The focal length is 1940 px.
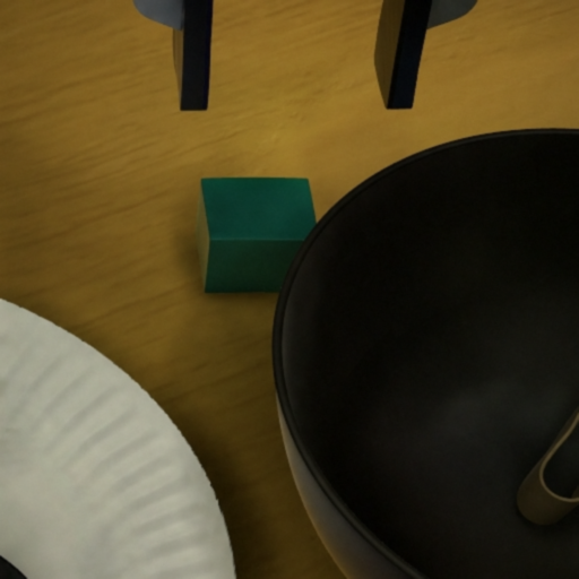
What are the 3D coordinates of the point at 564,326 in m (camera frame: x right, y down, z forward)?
(0.078, 0.010, 0.549)

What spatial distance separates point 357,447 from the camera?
1.676 feet

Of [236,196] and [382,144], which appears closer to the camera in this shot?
[236,196]

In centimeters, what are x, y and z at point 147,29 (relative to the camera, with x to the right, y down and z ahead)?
(-4.8, -8.7, 65.3)

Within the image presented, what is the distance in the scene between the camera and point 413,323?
1.754 ft

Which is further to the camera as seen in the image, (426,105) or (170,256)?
(426,105)

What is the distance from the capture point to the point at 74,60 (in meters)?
0.639

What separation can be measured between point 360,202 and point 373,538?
0.110 m

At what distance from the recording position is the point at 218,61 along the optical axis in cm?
64.5

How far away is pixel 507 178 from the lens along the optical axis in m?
0.531

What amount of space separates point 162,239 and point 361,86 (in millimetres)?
100

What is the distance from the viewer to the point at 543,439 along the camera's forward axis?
53.2cm

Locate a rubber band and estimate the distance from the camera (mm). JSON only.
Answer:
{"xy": [552, 504], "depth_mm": 504}

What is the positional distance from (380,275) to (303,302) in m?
0.039

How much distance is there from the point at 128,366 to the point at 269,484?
5.6 centimetres

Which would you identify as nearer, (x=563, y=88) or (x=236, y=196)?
(x=236, y=196)

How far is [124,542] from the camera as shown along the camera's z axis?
491mm

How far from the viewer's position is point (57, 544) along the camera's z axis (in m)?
0.496
